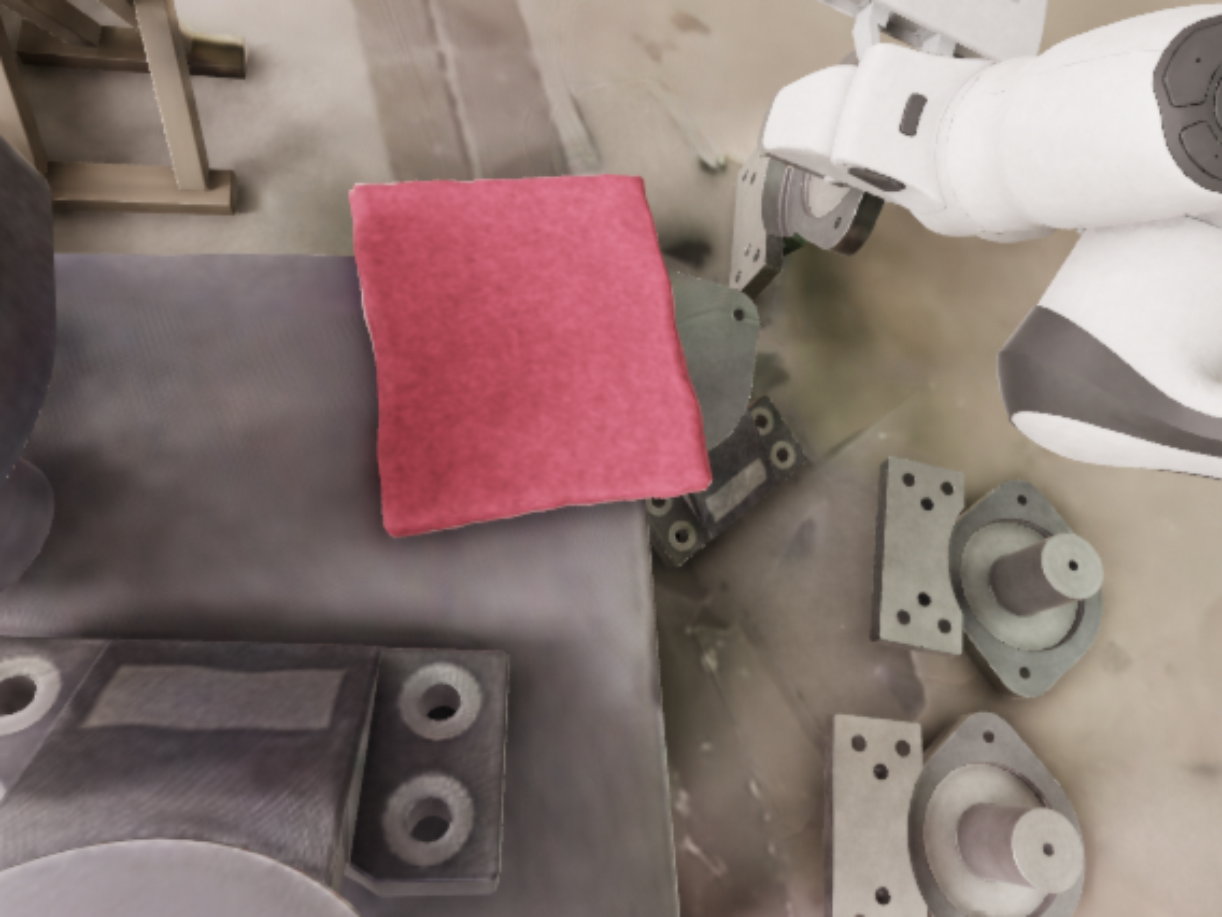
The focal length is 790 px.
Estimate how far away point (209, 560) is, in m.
0.246
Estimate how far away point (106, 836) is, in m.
0.170
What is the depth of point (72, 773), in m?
0.181
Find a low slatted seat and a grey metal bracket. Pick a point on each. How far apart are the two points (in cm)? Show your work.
Low slatted seat: at (50, 29), depth ≈ 60.0 cm
Grey metal bracket: at (988, 577), depth ≈ 63.0 cm
Gap across the image ≈ 83.7 cm
Depth gap = 63.0 - 60.0 = 3.0 cm
Straight-line distance = √(gap across the image² + depth gap²) = √(83.7² + 3.0²) = 83.8 cm
